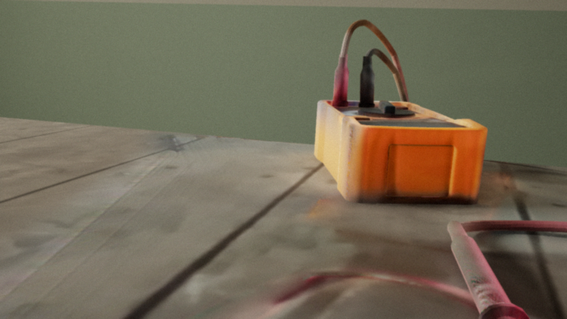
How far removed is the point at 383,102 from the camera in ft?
1.09

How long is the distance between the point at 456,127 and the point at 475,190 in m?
0.03

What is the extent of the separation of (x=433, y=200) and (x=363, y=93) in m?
0.12

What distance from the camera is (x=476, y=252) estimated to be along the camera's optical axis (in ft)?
0.58

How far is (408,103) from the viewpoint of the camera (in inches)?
14.86

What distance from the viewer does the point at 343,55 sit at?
0.37 m

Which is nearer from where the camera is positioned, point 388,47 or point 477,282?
point 477,282

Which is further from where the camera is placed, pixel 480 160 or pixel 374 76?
pixel 374 76

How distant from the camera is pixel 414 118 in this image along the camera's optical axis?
0.32 metres

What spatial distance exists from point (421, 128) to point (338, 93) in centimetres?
11.5

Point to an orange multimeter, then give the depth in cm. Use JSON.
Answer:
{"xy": [412, 159], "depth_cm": 26.1}

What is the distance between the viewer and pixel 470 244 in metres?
0.18

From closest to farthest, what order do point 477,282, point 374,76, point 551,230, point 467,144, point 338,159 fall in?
point 477,282
point 551,230
point 467,144
point 338,159
point 374,76

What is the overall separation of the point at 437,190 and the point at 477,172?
0.02m

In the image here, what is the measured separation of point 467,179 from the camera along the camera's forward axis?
10.52 inches

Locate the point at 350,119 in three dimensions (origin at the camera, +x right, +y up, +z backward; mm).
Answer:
(32, 19, -275)

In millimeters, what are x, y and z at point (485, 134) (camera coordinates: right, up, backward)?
(94, 12, -265)

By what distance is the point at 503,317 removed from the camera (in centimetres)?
13.6
